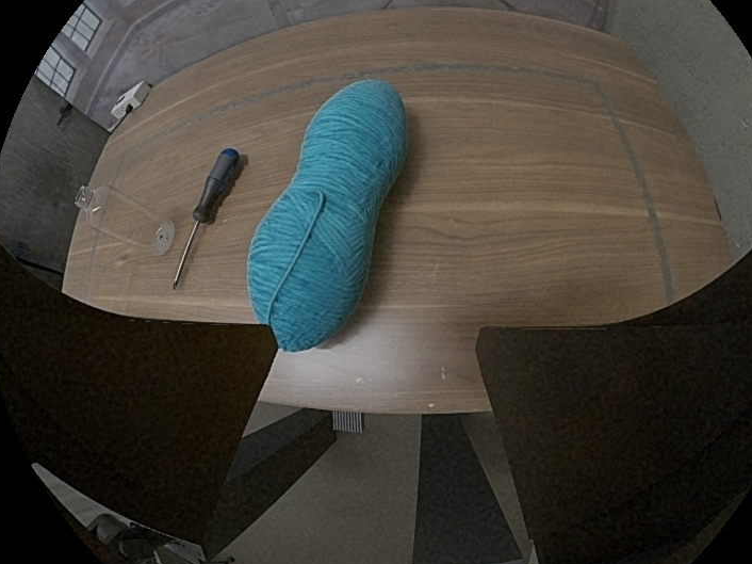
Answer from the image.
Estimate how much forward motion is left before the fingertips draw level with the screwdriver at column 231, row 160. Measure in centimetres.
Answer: 29.0
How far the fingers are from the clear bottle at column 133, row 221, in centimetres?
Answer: 38.6
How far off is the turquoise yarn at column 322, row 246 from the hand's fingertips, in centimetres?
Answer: 13.6
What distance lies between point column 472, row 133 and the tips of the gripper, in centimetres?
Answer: 32.5
